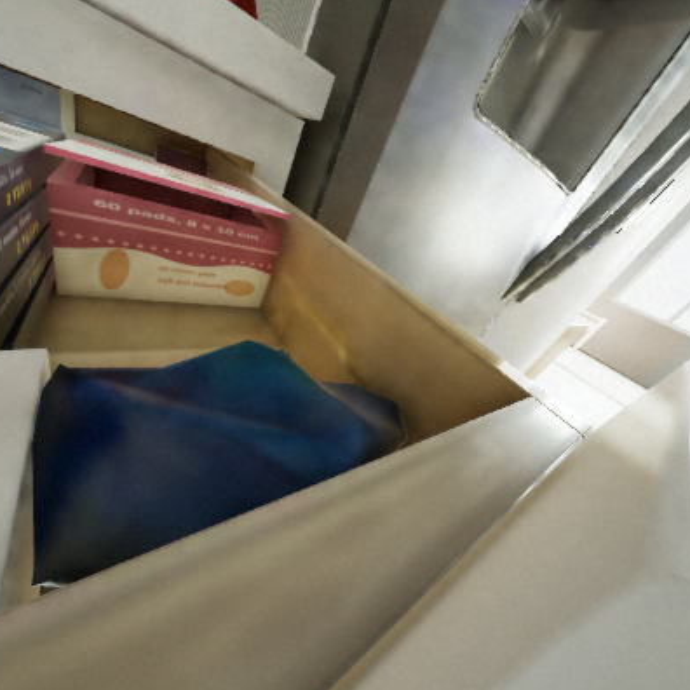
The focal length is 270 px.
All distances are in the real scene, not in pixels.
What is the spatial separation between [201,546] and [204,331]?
0.585ft

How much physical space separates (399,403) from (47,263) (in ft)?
0.716

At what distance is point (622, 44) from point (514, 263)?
0.295m

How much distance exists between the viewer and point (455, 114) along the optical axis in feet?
0.771

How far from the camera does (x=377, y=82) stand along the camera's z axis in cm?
22.6

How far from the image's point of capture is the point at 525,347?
0.793 meters

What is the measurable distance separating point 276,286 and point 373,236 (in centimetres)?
12.5

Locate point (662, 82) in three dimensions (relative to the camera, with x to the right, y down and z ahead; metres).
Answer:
(0.399, -0.344, 0.373)

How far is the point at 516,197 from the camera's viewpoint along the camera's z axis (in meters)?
0.346

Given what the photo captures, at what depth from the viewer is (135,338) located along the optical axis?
0.148m

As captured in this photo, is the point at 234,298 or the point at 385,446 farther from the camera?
the point at 234,298

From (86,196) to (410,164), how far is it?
251 millimetres

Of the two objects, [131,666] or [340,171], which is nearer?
[131,666]

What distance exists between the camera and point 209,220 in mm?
162

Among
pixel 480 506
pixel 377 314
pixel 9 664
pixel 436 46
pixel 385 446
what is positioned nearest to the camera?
pixel 9 664

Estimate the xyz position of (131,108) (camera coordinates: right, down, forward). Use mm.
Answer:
(-188, -209, 191)

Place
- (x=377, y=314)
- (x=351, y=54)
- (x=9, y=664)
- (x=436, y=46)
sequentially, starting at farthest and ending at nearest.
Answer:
(x=351, y=54) → (x=436, y=46) → (x=377, y=314) → (x=9, y=664)

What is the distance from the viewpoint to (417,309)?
126 millimetres

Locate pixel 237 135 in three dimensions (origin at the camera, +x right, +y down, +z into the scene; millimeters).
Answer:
(-115, -224, 248)

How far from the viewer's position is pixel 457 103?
23.0cm

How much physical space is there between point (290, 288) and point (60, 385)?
15.1 cm

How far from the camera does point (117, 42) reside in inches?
6.43

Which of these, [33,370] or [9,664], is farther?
[33,370]
